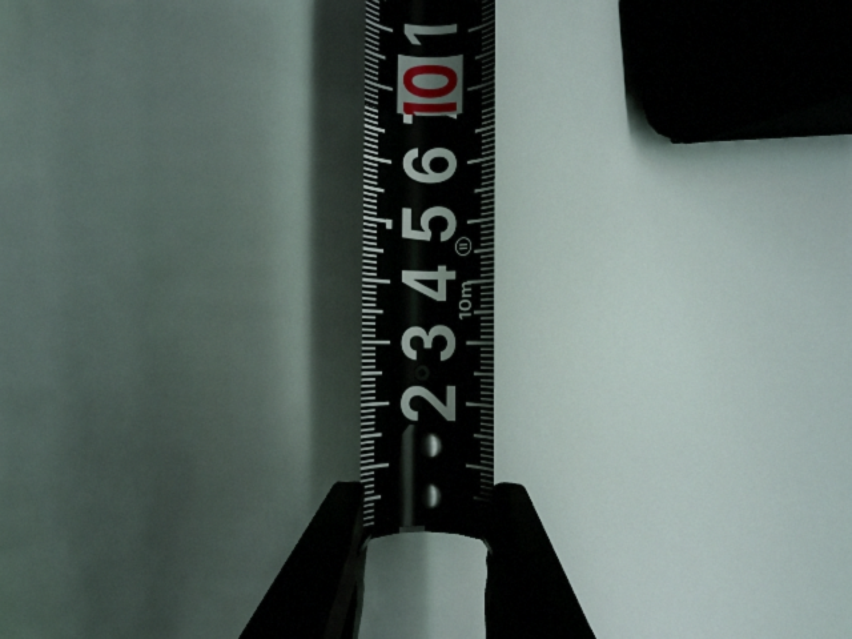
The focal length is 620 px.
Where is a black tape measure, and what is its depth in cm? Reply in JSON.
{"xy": [443, 289], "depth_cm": 10.4}
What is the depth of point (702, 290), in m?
0.152
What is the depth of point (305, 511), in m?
0.150
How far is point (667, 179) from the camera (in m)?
0.154
